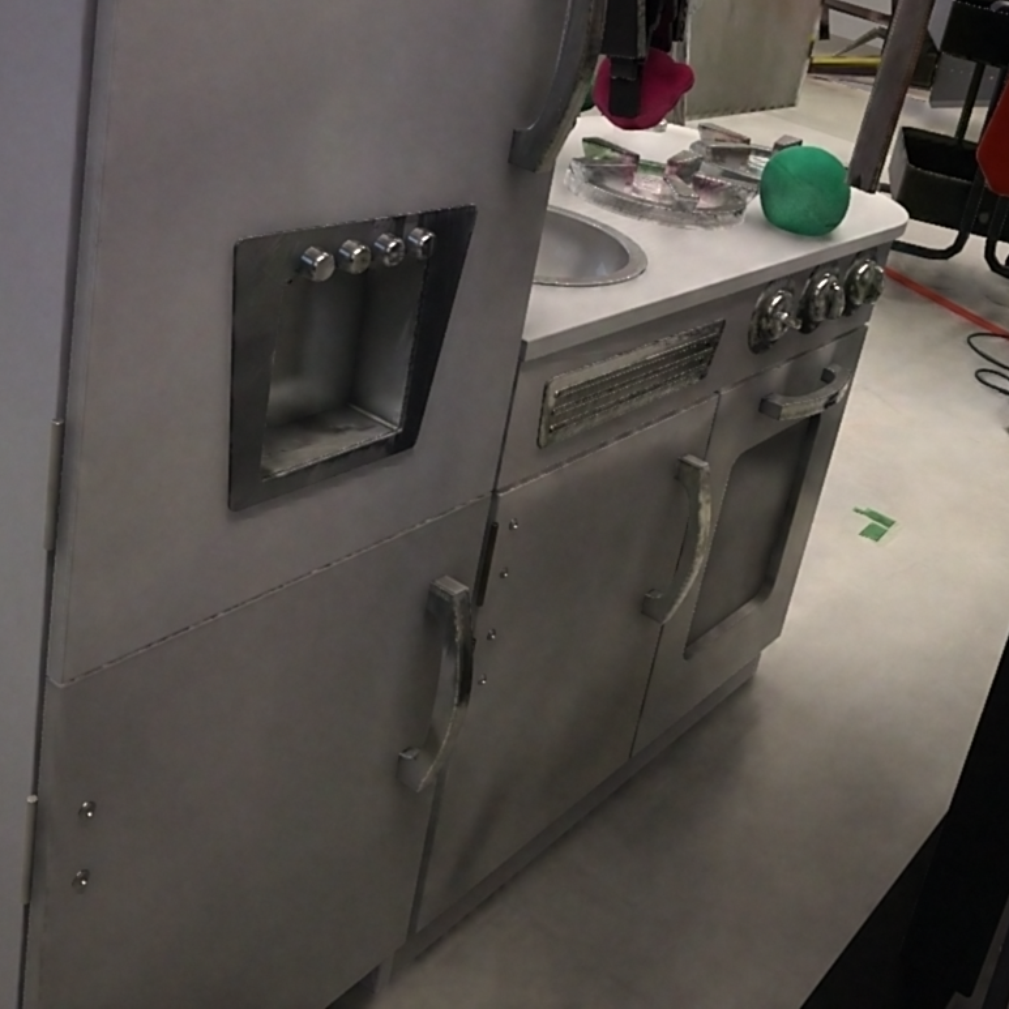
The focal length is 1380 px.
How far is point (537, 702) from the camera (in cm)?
84.7
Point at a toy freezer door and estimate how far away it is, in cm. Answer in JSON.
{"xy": [184, 796], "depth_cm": 58.7}
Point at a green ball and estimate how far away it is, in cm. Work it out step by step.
Location: (802, 189)
Edges: (759, 191), (850, 191)
Apparent span = 850 − 759 = 91 px
Physical span ≈ 6.5 cm
Distance = focal length × physical span / apparent span = 1380 × 6.5 / 91 = 98.6 cm
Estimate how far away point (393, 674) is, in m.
0.693
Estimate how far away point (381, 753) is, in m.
0.712
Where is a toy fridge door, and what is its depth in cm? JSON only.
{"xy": [435, 73], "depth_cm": 55.3}
